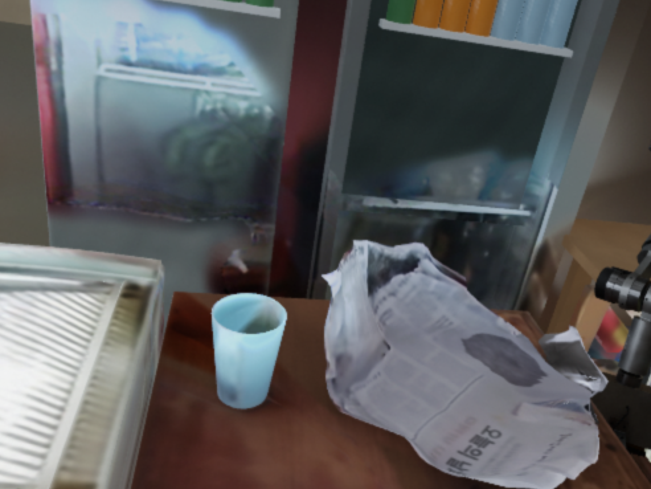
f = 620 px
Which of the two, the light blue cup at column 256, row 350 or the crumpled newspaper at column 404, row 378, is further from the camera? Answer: I'd go with the crumpled newspaper.
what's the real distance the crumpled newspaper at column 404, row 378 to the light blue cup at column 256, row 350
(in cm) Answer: About 22.3 cm.
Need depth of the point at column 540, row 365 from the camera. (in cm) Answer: Somewhere near 81.8 cm.
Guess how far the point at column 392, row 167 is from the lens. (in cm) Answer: Roughly 150.3 cm.
